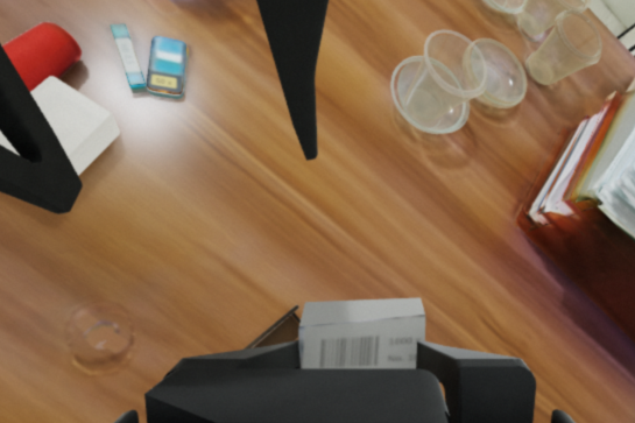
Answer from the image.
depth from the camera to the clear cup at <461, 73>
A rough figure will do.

52 cm

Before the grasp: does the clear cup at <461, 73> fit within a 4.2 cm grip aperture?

no

